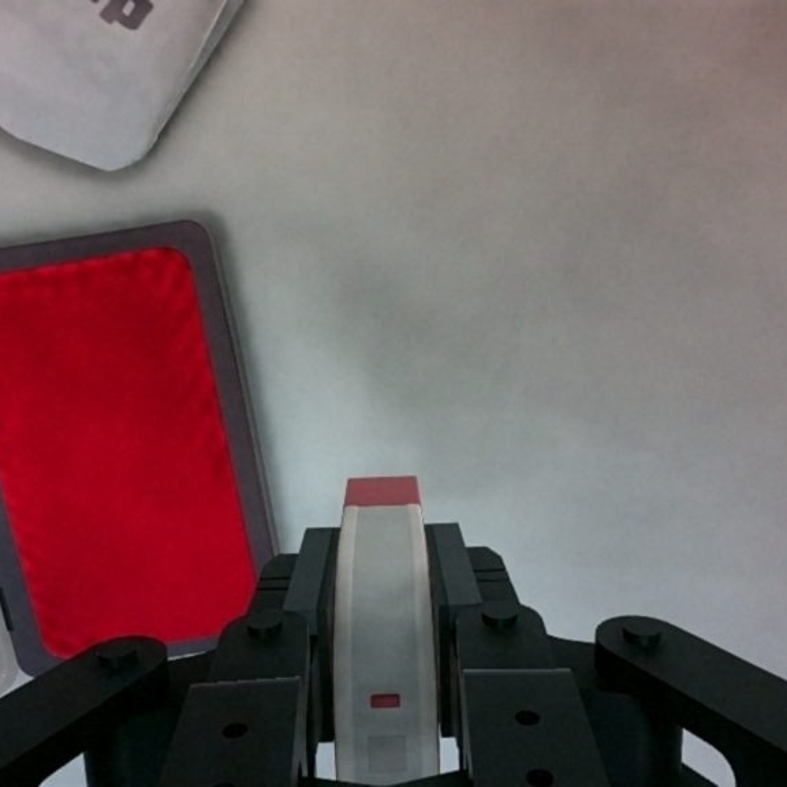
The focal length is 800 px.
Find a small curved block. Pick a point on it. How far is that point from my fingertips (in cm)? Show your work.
Where the fingertips would meet: at (384, 588), depth ≈ 14.9 cm
Small curved block: at (398, 656), depth ≈ 12.1 cm
Ahead = object depth − fingertip depth = 12.1 − 14.9 = -2.8 cm
Right of the fingertips ≈ 0.3 cm
Down from the fingertips ≈ 0.4 cm
Total distance = √(ahead² + right² + down²) = √((-2.8)² + 0.3² + 0.4²) = 2.8 cm
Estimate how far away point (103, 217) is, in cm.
22.1
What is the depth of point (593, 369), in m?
0.23
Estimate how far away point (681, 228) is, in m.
0.22
